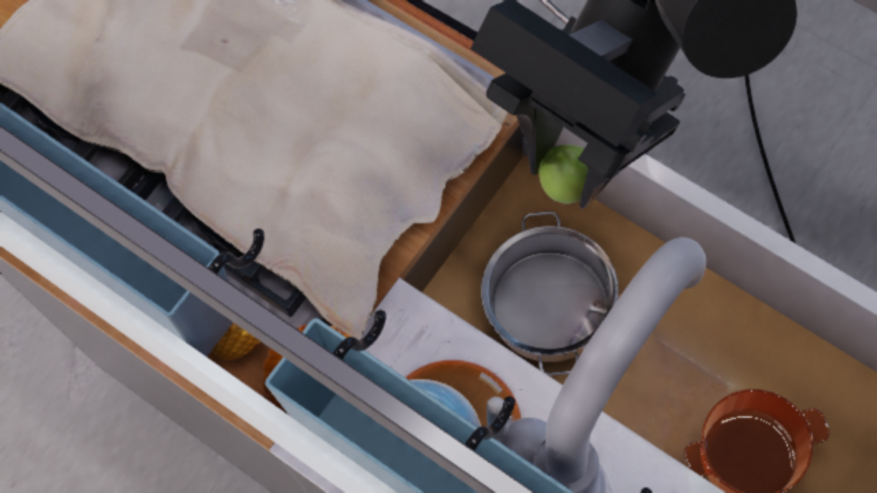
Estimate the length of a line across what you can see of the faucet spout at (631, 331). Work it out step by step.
True span ≈ 14.8 cm
Opposite edges: (548, 471), (688, 238)
Span in pixels = √((688 − 548)² + (471 − 238)²) = 272 px
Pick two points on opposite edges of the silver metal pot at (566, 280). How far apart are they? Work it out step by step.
True span ≈ 9.5 cm
Opposite edges: (508, 345), (586, 236)
Span in pixels = √((586 − 508)² + (345 − 236)²) = 134 px
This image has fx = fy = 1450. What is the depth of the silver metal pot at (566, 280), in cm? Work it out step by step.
Distance = focal length × true span ÷ span in pixels = 1450 × 9.5 ÷ 134 = 102.8 cm
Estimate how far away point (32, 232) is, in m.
0.849
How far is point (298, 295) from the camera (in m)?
0.908
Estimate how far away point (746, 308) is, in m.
1.015
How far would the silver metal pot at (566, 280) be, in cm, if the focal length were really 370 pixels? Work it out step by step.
Distance = focal length × true span ÷ span in pixels = 370 × 9.5 ÷ 134 = 26.2 cm
